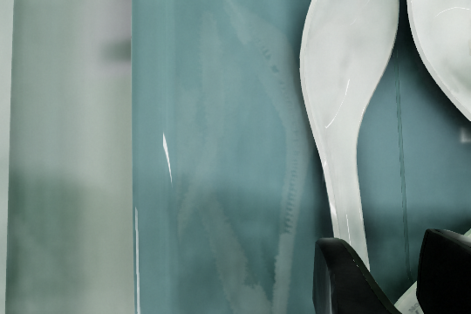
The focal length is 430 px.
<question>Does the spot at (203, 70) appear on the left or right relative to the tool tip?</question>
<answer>left</answer>
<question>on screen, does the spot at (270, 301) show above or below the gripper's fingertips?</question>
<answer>below</answer>
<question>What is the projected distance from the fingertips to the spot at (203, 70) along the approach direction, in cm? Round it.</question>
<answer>3</answer>
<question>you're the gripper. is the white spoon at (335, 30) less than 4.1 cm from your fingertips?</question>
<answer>no</answer>
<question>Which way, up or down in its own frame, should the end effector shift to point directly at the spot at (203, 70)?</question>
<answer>up</answer>
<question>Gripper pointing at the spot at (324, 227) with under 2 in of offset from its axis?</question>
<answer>yes</answer>
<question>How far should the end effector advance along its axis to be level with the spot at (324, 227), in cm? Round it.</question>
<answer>6</answer>
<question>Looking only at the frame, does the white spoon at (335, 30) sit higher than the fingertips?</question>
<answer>yes</answer>
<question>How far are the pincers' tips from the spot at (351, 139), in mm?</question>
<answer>71</answer>
